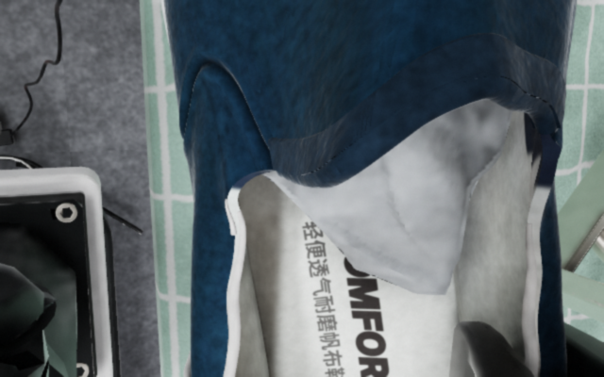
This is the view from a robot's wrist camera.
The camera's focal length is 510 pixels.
Point (380, 128) sits 2.1 inches from the camera.
The range offset of point (47, 254) beyond point (370, 221) is 3.3 inches.
From the viewpoint of this photo, point (382, 158) is 3.8 inches away.
